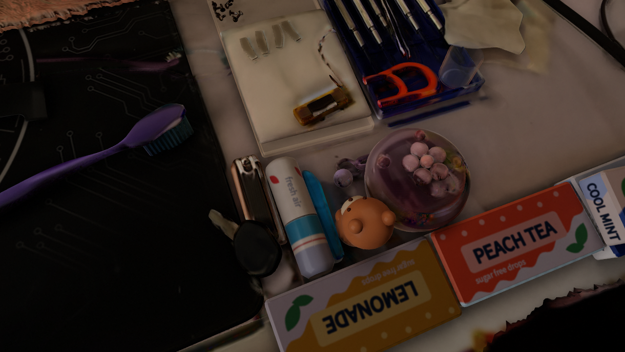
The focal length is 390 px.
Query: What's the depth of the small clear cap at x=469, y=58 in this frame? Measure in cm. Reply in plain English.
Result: Estimated at 23 cm.
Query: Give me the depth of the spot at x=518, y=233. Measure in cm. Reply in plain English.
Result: 19 cm from the camera.
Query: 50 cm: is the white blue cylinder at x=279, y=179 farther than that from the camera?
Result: No
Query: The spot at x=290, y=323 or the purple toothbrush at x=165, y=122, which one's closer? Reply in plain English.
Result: It's the spot at x=290, y=323.
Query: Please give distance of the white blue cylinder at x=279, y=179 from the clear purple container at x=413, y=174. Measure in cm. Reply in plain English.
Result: I get 6 cm.
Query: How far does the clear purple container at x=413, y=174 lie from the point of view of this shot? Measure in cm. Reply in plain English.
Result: Around 18 cm.
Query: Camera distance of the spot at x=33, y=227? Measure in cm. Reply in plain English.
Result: It's about 20 cm away.
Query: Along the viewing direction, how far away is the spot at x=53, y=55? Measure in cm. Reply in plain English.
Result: About 24 cm.
